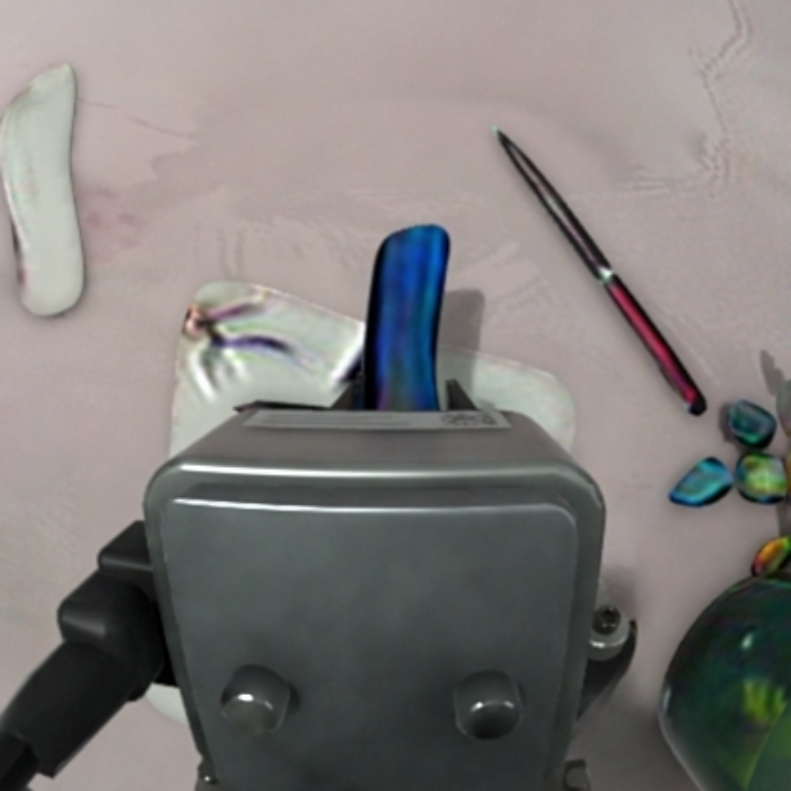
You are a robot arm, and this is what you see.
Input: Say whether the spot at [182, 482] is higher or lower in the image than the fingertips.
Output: lower
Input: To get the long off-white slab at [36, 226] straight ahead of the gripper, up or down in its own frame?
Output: up
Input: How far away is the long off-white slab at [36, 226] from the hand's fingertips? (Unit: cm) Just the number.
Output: 23.5
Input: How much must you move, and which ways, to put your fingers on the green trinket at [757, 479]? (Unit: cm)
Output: right: 20.7; down: 9.8; forward: 3.9
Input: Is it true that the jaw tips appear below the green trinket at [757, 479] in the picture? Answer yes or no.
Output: no
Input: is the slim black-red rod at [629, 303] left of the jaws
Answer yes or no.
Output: no
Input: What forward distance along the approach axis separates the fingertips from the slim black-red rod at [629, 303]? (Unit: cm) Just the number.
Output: 9.5
